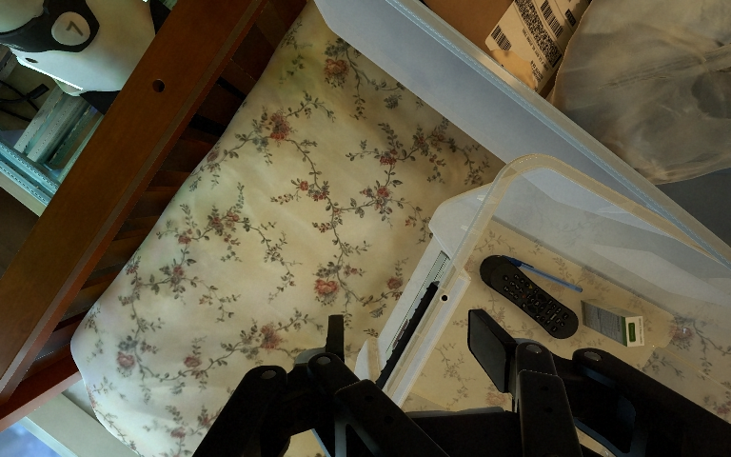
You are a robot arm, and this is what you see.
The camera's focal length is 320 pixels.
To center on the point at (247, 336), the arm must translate left.
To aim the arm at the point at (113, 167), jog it 12 inches to the left and 3 inches up.
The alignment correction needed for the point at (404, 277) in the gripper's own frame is 3 inches to the right and 4 inches down.
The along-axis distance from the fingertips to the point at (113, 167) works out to 10 inches.
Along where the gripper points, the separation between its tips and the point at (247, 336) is 13 inches.
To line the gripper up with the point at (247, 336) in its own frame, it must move 7 inches down.
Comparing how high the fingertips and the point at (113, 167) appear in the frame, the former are lower.
